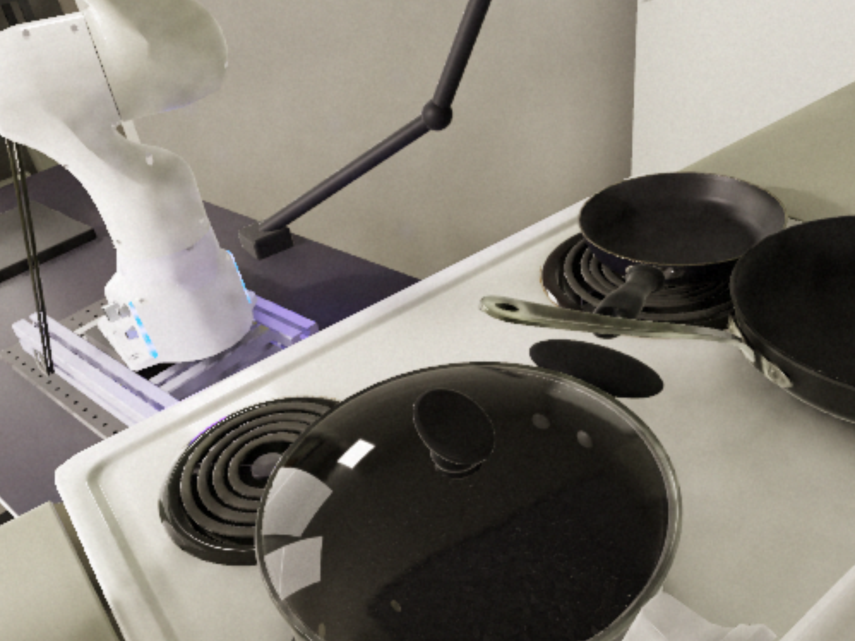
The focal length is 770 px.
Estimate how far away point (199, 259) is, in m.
0.899
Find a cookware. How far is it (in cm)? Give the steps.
Position in the image: (442, 465)
Endpoints: (255, 526), (681, 526)
Span in the image = 681 − 255 = 426 px
Real span ≈ 22.5 cm
Distance = focal length × real span / span in the image = 770 × 22.5 / 426 = 40.7 cm
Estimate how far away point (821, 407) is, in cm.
57.7
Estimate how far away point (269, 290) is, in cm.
121.1
